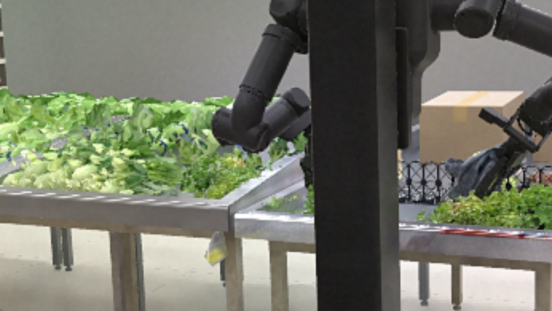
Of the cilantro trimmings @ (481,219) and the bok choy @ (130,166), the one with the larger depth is the bok choy.
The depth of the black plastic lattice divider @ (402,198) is eleven feet.
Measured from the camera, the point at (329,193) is eight feet away.
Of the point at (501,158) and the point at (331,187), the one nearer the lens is the point at (331,187).
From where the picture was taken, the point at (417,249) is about nine feet away.
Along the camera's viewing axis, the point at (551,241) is nine feet out.
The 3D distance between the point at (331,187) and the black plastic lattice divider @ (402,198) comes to three feet.
